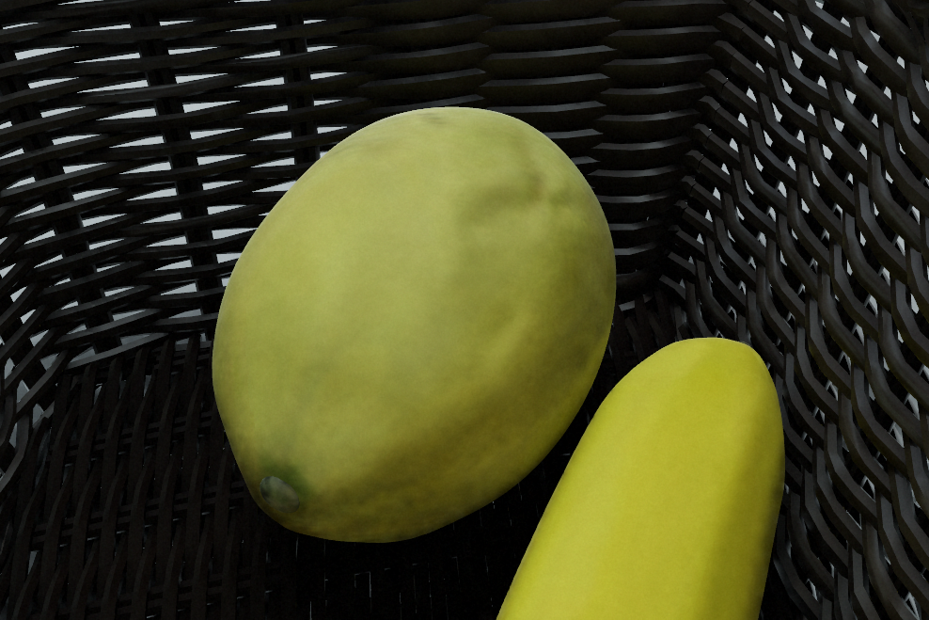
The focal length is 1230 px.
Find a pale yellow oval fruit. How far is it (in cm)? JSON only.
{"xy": [386, 429], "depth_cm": 17.2}
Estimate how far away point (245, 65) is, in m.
0.235
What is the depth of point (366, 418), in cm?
17.2
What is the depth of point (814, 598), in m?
0.192
